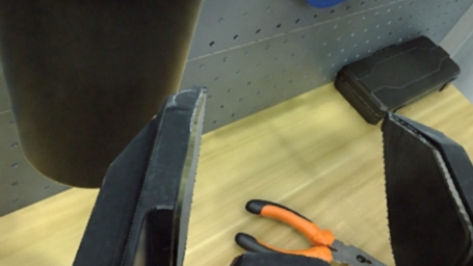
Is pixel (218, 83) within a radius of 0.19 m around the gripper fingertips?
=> Nope
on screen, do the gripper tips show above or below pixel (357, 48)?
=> Below
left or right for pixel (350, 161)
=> Right
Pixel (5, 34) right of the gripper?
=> Nope
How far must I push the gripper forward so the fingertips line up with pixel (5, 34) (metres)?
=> Approx. 0.032 m
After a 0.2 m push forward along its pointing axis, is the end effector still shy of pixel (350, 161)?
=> Yep
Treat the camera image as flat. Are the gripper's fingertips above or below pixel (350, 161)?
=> Above
